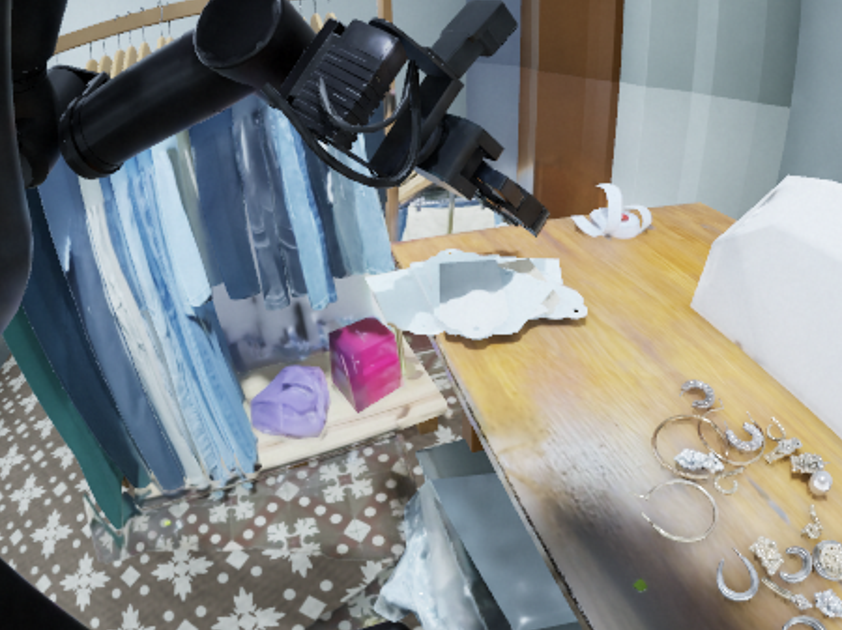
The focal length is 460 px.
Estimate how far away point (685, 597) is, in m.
0.189
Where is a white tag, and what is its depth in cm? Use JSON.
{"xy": [522, 288], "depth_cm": 43.8}
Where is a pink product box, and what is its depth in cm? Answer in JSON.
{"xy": [365, 371], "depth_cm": 143.6}
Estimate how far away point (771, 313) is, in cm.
33.4
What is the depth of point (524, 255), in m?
0.538
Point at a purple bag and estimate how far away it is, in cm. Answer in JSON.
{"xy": [290, 406], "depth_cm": 124.7}
